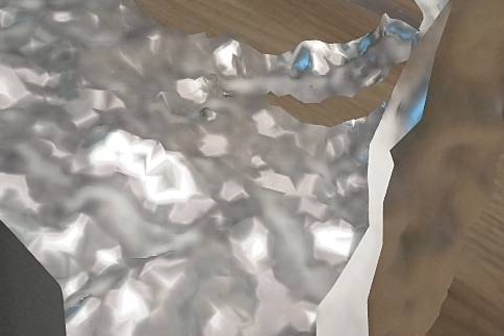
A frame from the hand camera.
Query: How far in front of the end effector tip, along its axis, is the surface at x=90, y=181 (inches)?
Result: approximately 2.6 in
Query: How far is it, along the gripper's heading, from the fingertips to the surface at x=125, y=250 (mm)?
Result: approximately 51 mm
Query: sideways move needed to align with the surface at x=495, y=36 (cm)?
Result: right 2.6 cm
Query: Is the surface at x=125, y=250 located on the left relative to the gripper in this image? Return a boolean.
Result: true
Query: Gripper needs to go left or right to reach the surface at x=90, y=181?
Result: left
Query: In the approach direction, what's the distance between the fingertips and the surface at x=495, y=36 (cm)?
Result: approximately 1.6 cm
